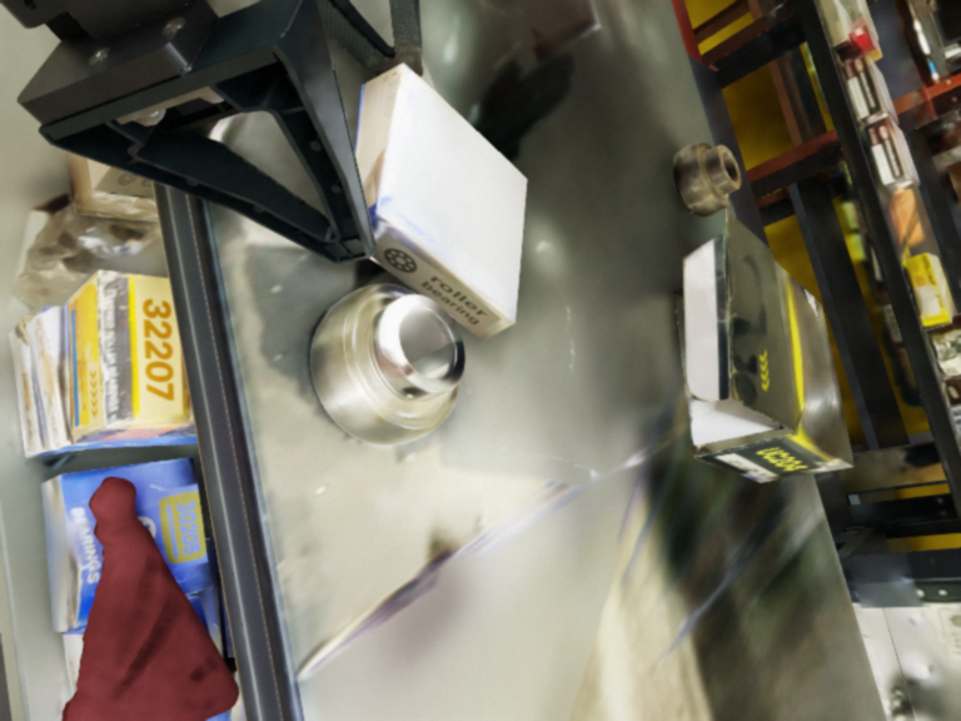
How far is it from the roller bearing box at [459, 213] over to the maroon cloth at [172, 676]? Around 10 in.
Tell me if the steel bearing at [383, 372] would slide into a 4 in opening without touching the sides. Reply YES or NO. YES
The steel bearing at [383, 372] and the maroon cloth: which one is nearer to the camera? Closer: the steel bearing
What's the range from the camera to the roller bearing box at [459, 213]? Roughly 9 in from the viewpoint.
